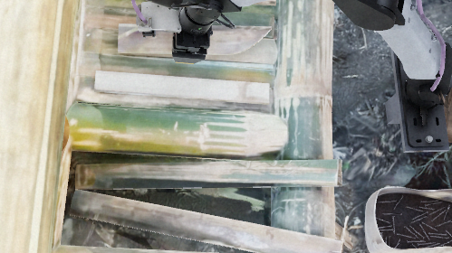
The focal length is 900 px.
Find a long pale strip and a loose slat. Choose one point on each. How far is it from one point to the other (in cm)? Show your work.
Long pale strip: pixel (116, 83), depth ≈ 162.4 cm
Loose slat: pixel (132, 179), depth ≈ 163.6 cm
Offset in the image plane ≈ 17.7 cm
Depth offset = 163.6 - 162.4 = 1.2 cm
Straight-line distance = √(offset in the image plane² + depth offset²) = √(17.7² + 1.2²) = 17.7 cm
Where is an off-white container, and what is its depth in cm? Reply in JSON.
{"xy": [373, 240], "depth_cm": 158.6}
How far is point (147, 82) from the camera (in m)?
1.63
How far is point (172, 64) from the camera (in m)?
1.66
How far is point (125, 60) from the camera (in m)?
1.65
